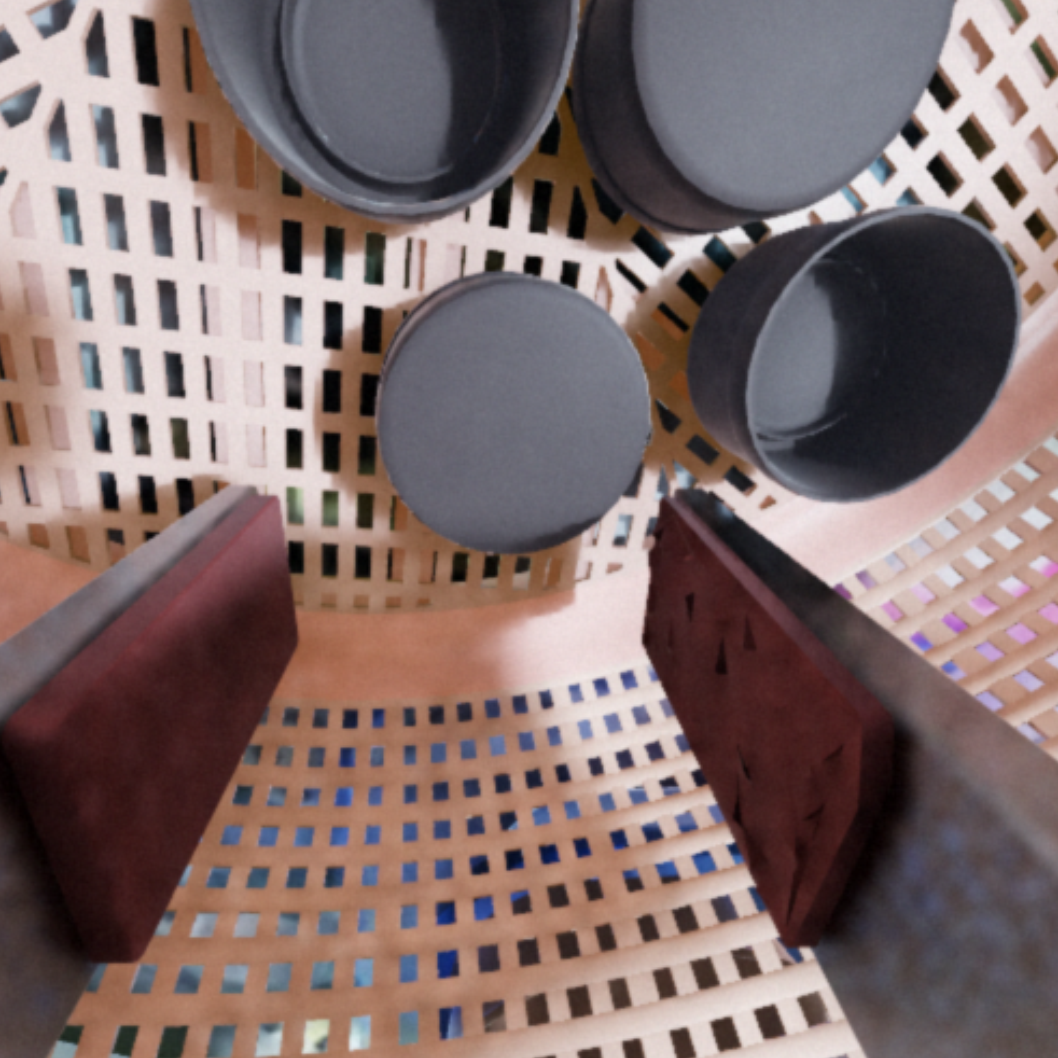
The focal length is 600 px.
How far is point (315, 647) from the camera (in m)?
0.098
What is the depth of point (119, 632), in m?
0.043
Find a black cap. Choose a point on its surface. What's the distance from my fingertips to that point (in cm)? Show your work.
Where the fingertips would meet: at (467, 571), depth ≈ 7.7 cm
Black cap: at (535, 360), depth ≈ 6.5 cm
Forward = object depth - fingertip depth = 6.5 - 7.7 = -1.2 cm
Right of the fingertips ≈ 0.8 cm
Down from the fingertips ≈ -2.3 cm
Total distance = √(forward² + right² + down²) = √((-1.2)² + 0.8² + (-2.3)²) = 2.7 cm
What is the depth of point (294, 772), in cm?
9.2
